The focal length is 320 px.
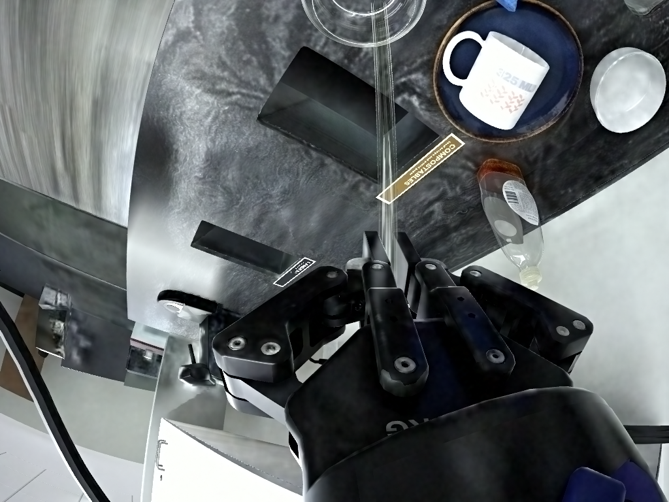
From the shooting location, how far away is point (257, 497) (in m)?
0.263

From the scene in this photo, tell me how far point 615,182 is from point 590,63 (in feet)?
0.588

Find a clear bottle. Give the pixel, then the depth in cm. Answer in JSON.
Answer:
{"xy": [499, 196], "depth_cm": 42.5}

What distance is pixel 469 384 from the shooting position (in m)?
0.075

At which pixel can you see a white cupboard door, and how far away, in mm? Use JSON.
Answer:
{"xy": [168, 494], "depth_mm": 681}

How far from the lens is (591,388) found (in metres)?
0.295

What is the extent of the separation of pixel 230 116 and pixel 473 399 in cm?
48.2

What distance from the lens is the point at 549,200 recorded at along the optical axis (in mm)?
436

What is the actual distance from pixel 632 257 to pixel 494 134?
269 millimetres

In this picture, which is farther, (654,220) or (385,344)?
(654,220)

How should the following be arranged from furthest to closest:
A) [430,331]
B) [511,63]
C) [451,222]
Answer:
[451,222]
[511,63]
[430,331]

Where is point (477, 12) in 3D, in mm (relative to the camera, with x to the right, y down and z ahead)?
(161, -267, 266)

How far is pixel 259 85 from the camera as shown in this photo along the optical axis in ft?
1.297

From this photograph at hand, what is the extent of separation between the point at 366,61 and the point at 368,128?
1.573 ft

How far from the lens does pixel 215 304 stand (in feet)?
3.466

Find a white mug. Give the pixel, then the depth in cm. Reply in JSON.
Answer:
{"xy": [507, 90], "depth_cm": 28.6}

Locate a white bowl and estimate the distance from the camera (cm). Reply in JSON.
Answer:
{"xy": [638, 78], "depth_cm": 27.0}

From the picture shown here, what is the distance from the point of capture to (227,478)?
1.134 feet

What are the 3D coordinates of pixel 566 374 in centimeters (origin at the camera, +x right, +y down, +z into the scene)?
(6.9, 3.7, 7.3)

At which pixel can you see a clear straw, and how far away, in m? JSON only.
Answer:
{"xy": [389, 237], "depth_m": 0.155}

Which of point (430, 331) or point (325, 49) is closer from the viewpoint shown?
point (430, 331)

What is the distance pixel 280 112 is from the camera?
491mm
